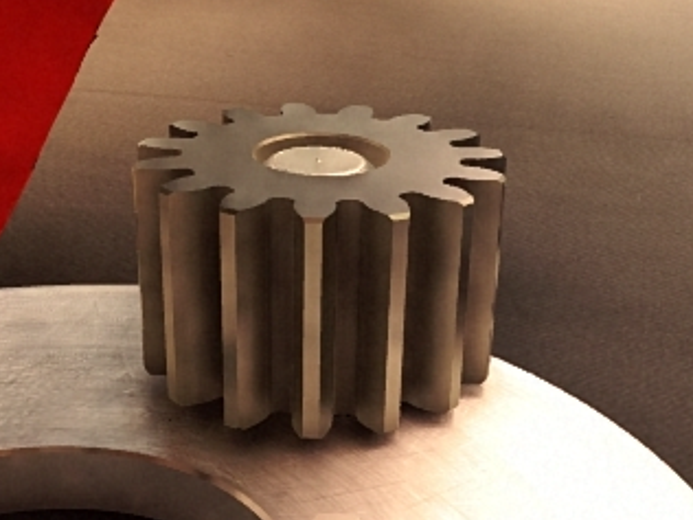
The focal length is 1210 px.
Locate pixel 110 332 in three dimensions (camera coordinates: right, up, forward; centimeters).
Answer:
(-3.0, -0.9, 15.4)

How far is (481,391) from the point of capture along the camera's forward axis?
0.466 ft

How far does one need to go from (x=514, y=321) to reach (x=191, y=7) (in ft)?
0.775

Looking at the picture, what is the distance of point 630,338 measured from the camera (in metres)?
0.175

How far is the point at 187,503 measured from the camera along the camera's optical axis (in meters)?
0.127

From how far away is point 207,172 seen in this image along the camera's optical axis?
0.131 m

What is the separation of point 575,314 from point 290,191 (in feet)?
0.232

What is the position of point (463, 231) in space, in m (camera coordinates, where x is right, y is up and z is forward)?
(0.012, 0.003, 0.126)

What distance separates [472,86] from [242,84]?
0.058 meters

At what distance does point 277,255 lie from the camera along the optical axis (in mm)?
127

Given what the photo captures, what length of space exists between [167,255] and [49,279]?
67 millimetres

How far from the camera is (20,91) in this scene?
0.096 metres

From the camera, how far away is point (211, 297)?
131 mm

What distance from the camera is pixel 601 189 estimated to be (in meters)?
0.235
